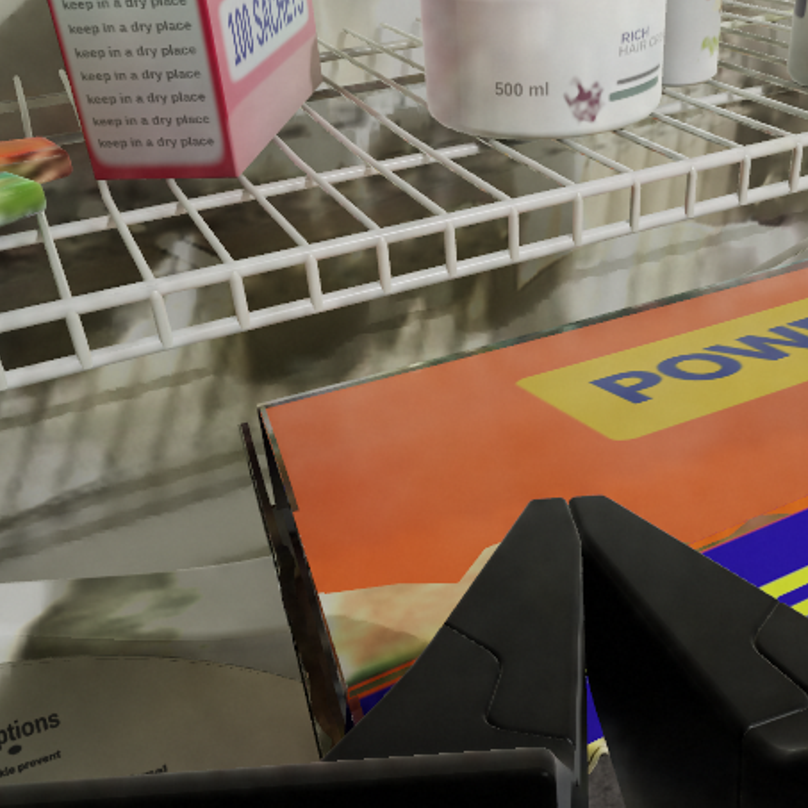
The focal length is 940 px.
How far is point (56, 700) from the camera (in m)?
0.386
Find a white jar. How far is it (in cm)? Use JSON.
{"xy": [511, 38], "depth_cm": 36.9}
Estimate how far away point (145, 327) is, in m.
0.657
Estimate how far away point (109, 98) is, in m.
0.361
